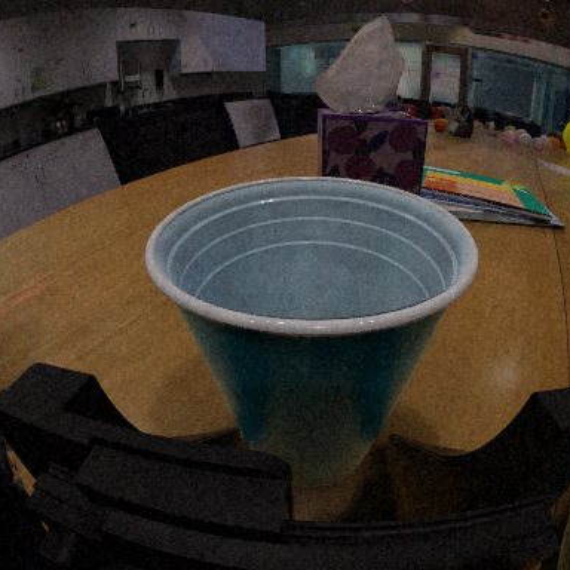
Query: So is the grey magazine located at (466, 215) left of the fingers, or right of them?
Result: Right.
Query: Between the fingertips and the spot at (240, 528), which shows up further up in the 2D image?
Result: The fingertips.
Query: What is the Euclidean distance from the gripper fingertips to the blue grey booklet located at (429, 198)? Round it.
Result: 16 inches.
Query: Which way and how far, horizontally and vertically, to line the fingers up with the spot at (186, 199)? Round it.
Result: Left 8 inches, up 2 inches.
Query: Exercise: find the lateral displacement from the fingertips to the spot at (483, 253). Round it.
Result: Right 7 inches.
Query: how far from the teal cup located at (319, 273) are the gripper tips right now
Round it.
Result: 3 inches.
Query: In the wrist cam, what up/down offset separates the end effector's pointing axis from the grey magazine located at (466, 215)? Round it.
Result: Up 2 inches.
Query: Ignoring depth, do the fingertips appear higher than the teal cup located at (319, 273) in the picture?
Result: No.
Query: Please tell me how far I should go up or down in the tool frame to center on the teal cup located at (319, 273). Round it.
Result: Up 3 inches.
